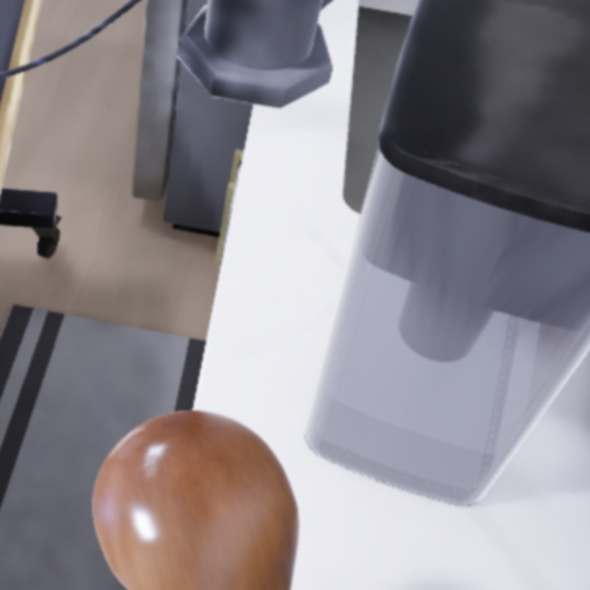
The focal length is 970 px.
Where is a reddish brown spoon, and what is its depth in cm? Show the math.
Position in the image: (227, 554)
Edges: (104, 555), (296, 555)
Span in pixels = 296 − 104 = 192 px
Real span ≈ 7.0 cm
Distance = focal length × real span / span in pixels = 970 × 7.0 / 192 = 35.4 cm
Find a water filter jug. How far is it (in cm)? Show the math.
Position in the image: (501, 286)
Edges: (337, 301), (569, 377)
Span in pixels = √((569 − 337)² + (377 − 301)²) = 244 px
Real span ≈ 12.4 cm
Distance = focal length × real span / span in pixels = 970 × 12.4 / 244 = 49.3 cm
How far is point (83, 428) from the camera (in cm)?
168.1
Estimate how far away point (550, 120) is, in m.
0.465
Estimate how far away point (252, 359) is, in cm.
66.9
